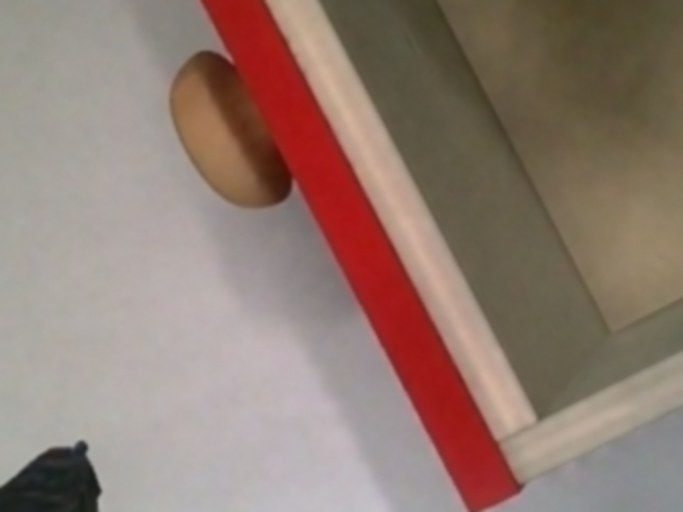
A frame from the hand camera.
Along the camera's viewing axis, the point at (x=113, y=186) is 29.3 cm out.
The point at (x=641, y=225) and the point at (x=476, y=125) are 3.7 cm apart.
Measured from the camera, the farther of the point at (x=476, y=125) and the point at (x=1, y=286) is the point at (x=1, y=286).
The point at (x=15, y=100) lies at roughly 29.5 cm from the camera.
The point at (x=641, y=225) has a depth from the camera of 27.4 cm.
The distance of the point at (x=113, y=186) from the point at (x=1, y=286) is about 2.7 cm.
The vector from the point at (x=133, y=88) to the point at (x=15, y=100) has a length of 2.1 cm.
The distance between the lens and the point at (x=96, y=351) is 29.5 cm.
